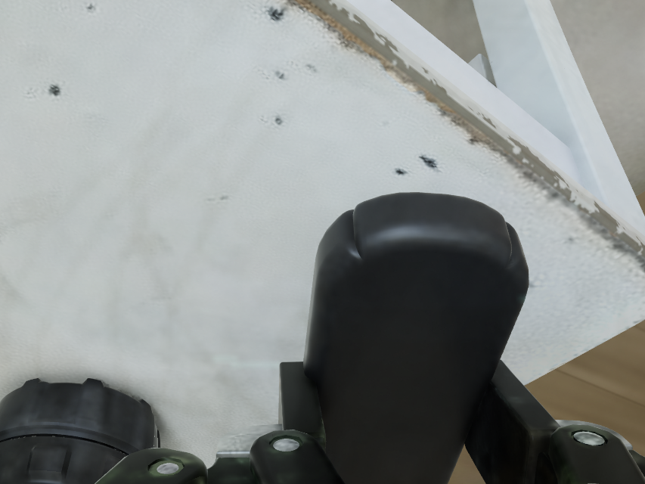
Which has the larger distance to the camera, the point at column 257, row 395 or the point at column 415, row 282? Answer in a sentence.
Answer: The more distant is the point at column 257, row 395.
Which has the larger distance to the camera, the point at column 18, row 286 or the point at column 460, row 205? Answer in a sentence.
Answer: The more distant is the point at column 18, row 286.
Which has the larger distance to the camera, the point at column 144, row 82 or the point at column 137, row 273? Answer in a sentence.
Answer: The more distant is the point at column 137, row 273.
please estimate depth for the point at column 444, row 310
Round it. Tell me briefly.
Answer: Roughly 5 inches from the viewpoint.
